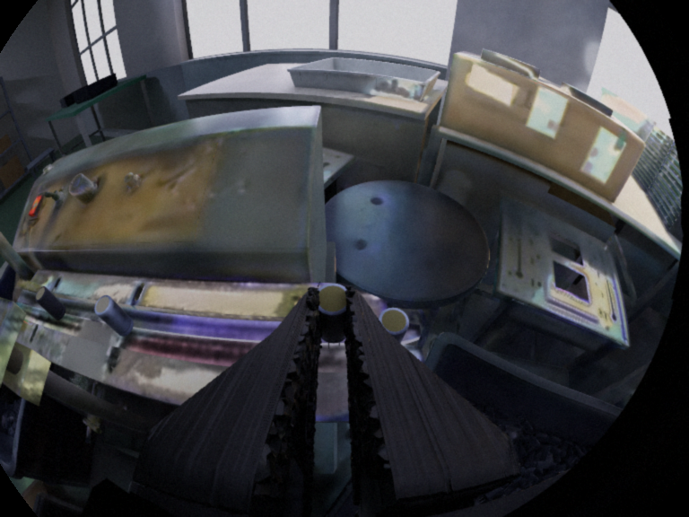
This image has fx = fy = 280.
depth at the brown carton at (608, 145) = 37 centimeters
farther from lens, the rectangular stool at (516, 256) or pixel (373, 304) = The rectangular stool at (516, 256)
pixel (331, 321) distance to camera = 9 centimeters
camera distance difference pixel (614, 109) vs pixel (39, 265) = 35 centimeters
